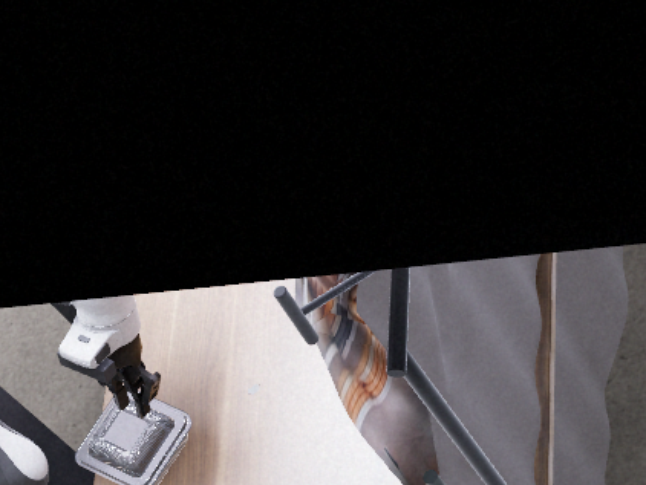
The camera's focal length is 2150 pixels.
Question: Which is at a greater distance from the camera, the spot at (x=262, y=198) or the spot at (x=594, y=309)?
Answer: The spot at (x=594, y=309).

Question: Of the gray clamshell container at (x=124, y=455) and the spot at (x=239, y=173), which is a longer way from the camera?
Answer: The gray clamshell container at (x=124, y=455).

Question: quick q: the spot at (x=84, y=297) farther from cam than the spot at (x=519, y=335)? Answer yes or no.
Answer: No.

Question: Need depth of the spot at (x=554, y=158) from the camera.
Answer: Approx. 151 cm.

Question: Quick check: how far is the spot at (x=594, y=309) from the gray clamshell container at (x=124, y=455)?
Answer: Approx. 83 cm.

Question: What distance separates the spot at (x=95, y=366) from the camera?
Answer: Approx. 315 cm.

